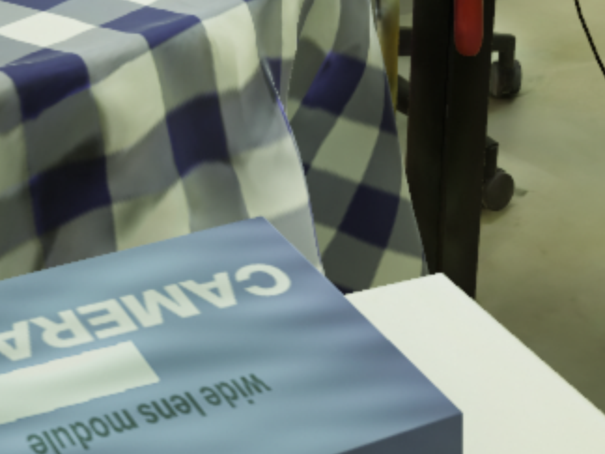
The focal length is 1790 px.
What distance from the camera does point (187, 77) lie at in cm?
102.9

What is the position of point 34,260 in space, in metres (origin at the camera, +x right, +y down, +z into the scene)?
(-0.153, 0.019, 1.027)

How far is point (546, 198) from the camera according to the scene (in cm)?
253.4

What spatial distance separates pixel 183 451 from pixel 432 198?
103.0cm

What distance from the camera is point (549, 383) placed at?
684 mm

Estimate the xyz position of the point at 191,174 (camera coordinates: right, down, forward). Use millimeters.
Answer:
(-64, -30, 1043)

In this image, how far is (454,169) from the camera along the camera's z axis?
151.5cm

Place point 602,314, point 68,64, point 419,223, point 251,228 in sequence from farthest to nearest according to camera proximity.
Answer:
point 602,314, point 419,223, point 68,64, point 251,228

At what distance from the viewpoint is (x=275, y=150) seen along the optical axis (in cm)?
107.1

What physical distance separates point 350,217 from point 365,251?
0.103 ft

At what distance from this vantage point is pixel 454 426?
54.6cm

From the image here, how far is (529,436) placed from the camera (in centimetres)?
65.1

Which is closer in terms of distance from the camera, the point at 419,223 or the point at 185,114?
the point at 185,114

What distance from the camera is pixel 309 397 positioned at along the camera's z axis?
551 millimetres

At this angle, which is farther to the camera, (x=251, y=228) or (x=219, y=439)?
(x=251, y=228)

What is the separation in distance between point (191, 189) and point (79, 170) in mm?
74

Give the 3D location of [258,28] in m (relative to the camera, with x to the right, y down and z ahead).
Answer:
(-0.026, -0.119, 1.075)

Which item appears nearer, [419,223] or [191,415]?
[191,415]

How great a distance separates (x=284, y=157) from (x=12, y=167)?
17.8 centimetres

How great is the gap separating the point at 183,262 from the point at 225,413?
3.91 inches

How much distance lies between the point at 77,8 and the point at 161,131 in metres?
0.091

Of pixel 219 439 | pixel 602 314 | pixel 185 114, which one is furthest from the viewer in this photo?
pixel 602 314

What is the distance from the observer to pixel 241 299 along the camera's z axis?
1.987 feet
